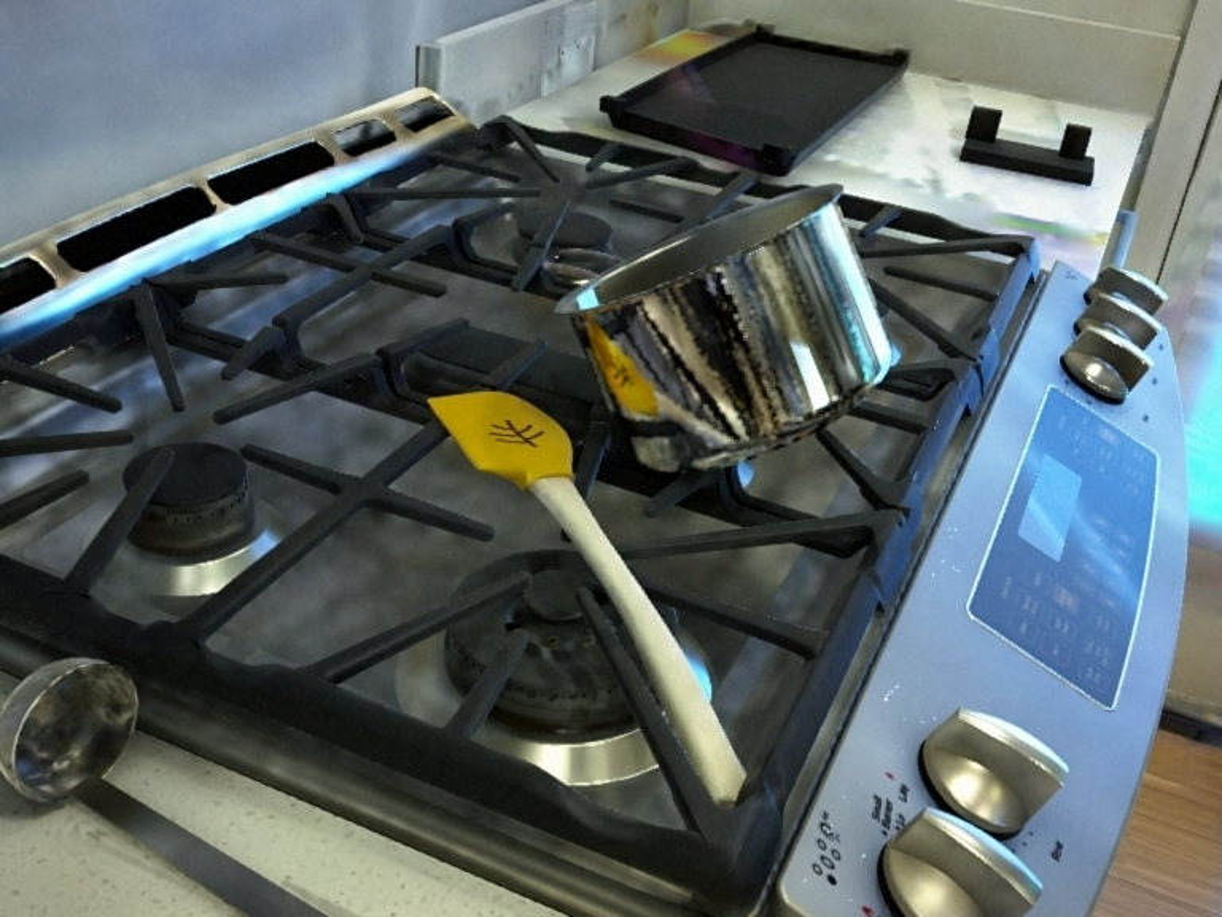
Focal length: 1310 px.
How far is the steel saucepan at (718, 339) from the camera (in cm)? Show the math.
Actual span ≈ 15.4 cm
Edges: (591, 372), (874, 299)
Span in pixels = √((874 − 591)² + (372 − 299)²) = 292 px
Depth = focal length × actual span / span in pixels = 1310 × 15.4 / 292 = 69.1 cm
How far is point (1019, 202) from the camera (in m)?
1.308
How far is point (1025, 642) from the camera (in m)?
0.665
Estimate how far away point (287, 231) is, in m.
0.964
